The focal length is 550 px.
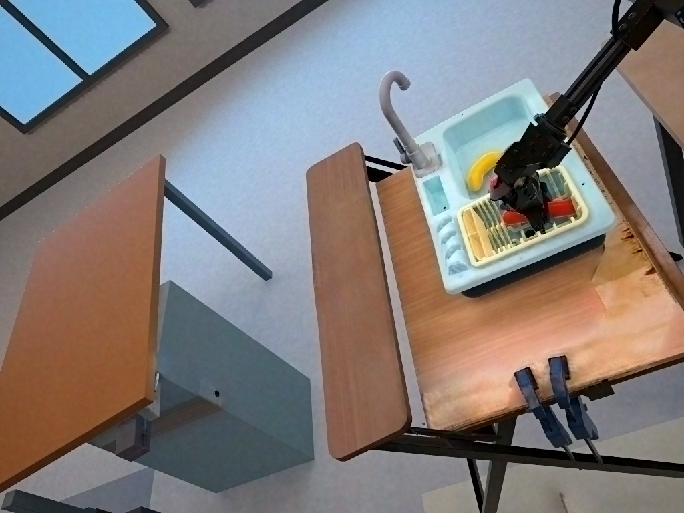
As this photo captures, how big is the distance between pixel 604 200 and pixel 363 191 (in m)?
0.438

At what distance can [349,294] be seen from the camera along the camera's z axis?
0.932 metres

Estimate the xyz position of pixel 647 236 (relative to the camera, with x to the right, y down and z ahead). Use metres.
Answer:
(0.456, -0.029, 0.820)

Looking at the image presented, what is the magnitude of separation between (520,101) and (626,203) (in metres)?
0.275

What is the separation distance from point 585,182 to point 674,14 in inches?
11.20

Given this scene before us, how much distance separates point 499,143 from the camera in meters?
1.042

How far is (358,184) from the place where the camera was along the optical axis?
108.6 centimetres

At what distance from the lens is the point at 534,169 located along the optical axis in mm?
717

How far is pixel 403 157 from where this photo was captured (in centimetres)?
101.5

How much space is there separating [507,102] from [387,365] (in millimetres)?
555

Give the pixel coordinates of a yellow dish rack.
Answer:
(481,250)

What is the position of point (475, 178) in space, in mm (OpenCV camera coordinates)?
(239, -140, 988)

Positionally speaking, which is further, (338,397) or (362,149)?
(362,149)

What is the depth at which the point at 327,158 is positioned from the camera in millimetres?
1196

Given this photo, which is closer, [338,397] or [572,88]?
[572,88]

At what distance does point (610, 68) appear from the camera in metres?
0.645

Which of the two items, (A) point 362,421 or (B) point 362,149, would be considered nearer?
(A) point 362,421

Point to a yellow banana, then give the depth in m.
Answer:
(475, 183), 0.986 m

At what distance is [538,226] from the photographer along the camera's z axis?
80.3 centimetres

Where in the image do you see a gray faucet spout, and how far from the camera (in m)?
(416,155), 0.992 m
